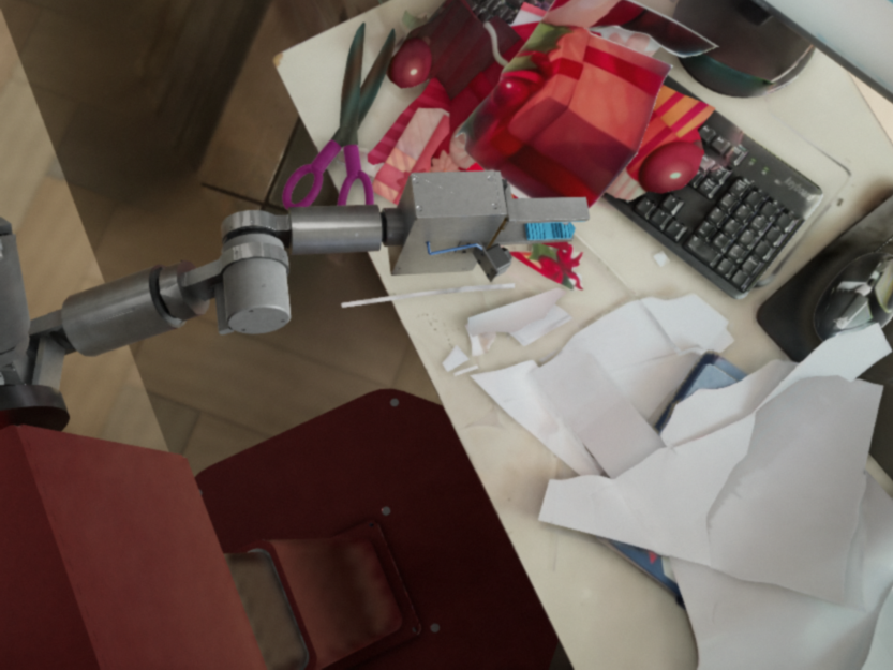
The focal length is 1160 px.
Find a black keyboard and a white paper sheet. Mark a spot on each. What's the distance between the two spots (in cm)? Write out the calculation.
Black keyboard: pixel (727, 232), depth ≈ 119.2 cm
White paper sheet: pixel (765, 495), depth ≈ 112.3 cm
Difference across the image ≈ 25.9 cm
Depth difference = 119.2 − 112.3 = 6.9 cm
Distance = √(difference across the image² + depth difference²) = √(25.9² + 6.9²) = 26.8 cm
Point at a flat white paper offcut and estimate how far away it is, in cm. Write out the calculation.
Pixel: (641, 345)
Edges: (589, 324), (677, 388)
Size in pixels = √((677 − 589)² + (388 − 324)²) = 109 px
True size ≈ 11.0 cm
Distance from the camera = focal length × true size / size in pixels = 1160 × 11.0 / 109 = 117.1 cm
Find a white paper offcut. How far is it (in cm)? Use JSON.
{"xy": [710, 437], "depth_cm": 114.6}
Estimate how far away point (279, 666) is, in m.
1.019
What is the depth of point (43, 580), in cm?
63.8
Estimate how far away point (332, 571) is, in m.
1.333
